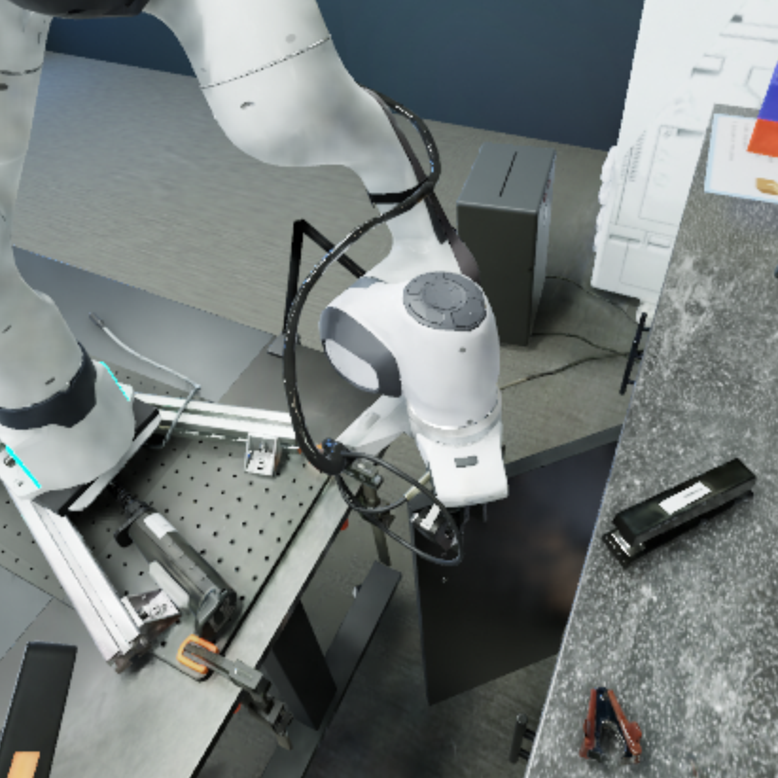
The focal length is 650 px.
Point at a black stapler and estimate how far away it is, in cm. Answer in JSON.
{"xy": [689, 508], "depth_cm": 62.9}
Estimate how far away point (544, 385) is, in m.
1.906
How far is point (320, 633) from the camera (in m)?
1.441
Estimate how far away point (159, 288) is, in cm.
234.9
